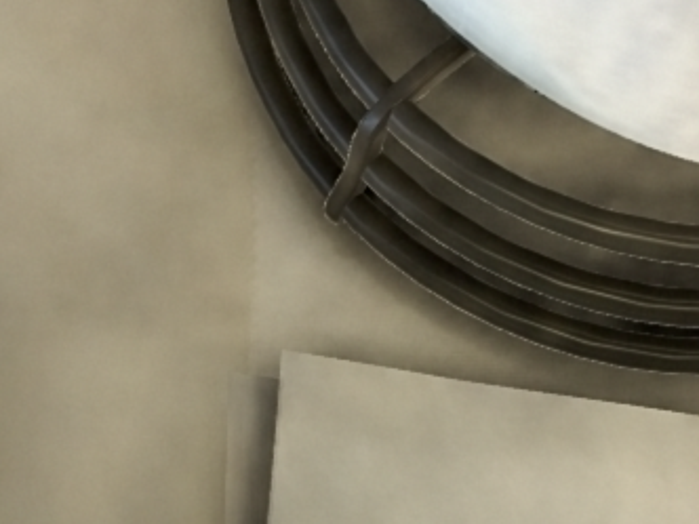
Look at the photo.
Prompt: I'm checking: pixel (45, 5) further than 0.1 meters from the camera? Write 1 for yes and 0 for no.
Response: 1

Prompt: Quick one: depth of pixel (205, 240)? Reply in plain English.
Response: Approximately 0.279 meters.

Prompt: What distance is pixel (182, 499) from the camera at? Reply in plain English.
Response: It's about 0.260 meters away.

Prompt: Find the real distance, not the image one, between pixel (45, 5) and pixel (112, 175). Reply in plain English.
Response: My estimate is 0.039 meters.

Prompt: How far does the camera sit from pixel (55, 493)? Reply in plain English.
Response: Depth: 0.259 meters.

